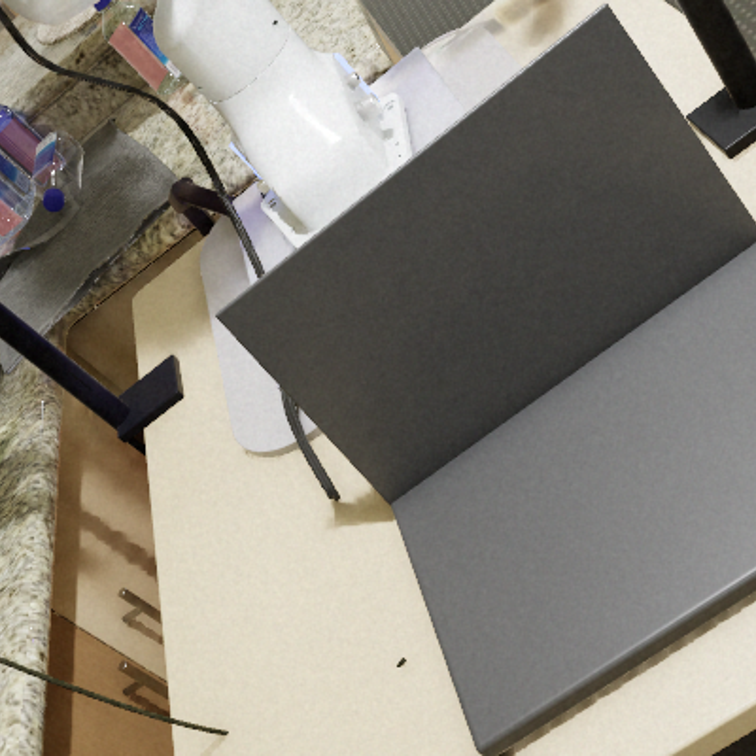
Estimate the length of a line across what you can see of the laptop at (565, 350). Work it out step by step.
Real span ≈ 34.6 cm
Edge pixels: (432, 139), (729, 608)
Span in the image = √((729 − 432)² + (608 − 139)²) = 555 px
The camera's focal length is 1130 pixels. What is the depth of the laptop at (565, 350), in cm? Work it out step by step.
Depth = focal length × real span ÷ span in the image = 1130 × 34.6 ÷ 555 = 70.4 cm
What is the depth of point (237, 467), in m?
1.04
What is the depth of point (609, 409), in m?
0.77
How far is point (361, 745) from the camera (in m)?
0.75
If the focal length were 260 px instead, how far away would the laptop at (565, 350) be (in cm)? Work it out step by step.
Depth = focal length × real span ÷ span in the image = 260 × 34.6 ÷ 555 = 16.2 cm
